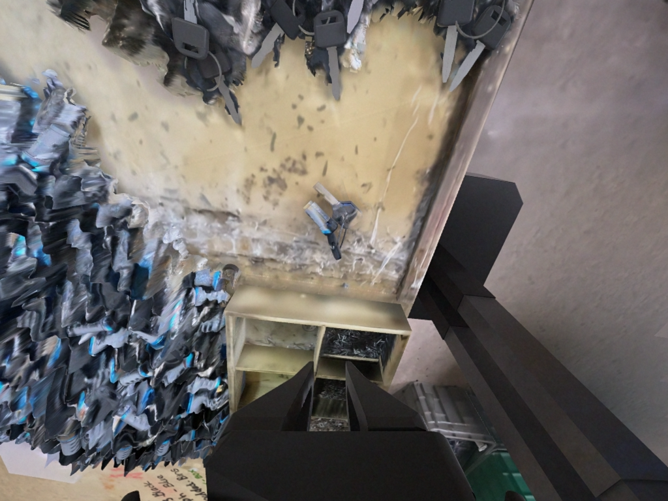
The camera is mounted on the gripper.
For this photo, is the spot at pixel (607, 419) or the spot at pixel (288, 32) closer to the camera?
the spot at pixel (288, 32)
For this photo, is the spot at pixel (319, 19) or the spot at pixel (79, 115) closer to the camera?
the spot at pixel (319, 19)
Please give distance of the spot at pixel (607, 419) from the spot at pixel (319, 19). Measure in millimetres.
about 553 mm
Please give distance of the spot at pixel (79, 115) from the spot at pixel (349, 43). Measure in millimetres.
about 211 mm
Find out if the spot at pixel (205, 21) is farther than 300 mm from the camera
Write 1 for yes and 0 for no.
0
